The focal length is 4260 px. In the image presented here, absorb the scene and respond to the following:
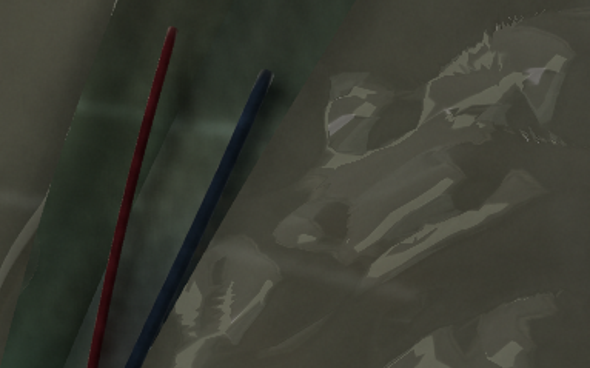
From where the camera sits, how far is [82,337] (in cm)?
53.1

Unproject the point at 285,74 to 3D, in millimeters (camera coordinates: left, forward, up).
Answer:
(1, 552, 14)

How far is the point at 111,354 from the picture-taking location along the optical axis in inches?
20.77

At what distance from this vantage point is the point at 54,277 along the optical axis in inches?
21.14

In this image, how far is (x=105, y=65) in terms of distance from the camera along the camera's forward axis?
557mm

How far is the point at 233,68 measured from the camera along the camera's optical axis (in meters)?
0.553

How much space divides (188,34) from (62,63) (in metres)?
0.038

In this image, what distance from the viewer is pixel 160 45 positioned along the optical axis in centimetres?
55.7

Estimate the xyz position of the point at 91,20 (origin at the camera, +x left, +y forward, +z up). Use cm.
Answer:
(2.8, 59.5, 2.3)

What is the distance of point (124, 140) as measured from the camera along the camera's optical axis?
54.8cm

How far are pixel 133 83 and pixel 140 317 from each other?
0.124ft

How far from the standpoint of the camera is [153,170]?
21.50 inches

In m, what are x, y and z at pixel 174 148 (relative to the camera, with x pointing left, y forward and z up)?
(0.015, 0.547, 0.005)

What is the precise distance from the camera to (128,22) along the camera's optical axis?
56.0 centimetres

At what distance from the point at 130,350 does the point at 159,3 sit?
0.182ft

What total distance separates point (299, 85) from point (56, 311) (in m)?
0.045

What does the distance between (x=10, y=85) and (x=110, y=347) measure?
0.072 m
